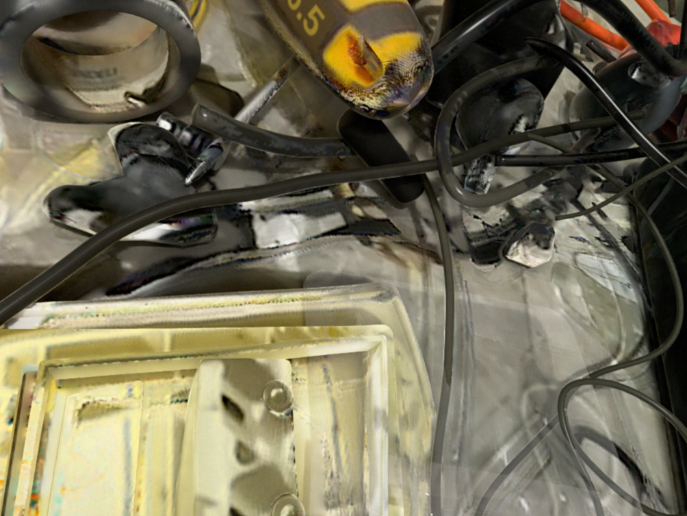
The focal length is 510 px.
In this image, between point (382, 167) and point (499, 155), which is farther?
point (499, 155)

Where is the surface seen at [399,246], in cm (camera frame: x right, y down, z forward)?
(1.8, -0.4, 16.2)

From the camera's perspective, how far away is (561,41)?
176 mm

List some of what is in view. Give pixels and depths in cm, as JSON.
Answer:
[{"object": "screwdriver", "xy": [288, 66], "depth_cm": 15.3}]

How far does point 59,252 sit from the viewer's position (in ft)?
0.370

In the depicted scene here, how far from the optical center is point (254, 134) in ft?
0.420

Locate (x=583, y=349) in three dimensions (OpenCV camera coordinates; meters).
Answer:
(0.087, 0.033, 0.182)

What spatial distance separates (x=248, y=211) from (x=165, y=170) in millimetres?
26

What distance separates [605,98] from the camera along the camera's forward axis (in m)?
0.166

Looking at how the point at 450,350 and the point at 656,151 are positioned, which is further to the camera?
the point at 656,151

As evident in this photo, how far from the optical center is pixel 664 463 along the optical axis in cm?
17.7

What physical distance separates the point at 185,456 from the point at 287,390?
2.2 cm

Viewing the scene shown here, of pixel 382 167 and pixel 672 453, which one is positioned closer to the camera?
pixel 382 167

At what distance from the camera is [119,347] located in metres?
0.103

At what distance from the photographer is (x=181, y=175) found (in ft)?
0.413

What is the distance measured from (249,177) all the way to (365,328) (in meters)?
0.055

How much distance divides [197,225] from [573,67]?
132mm

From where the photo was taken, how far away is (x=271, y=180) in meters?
0.149
